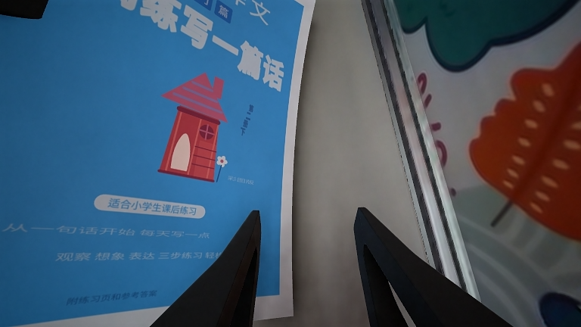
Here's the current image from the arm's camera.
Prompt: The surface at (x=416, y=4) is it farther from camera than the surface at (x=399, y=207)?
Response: Yes.

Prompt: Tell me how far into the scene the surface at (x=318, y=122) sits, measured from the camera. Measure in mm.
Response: 190 millimeters.

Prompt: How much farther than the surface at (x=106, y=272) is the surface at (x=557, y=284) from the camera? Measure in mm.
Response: 46 millimeters.

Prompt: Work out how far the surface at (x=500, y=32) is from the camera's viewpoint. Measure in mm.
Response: 155 millimeters.

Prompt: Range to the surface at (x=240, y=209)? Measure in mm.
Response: 135 millimeters.

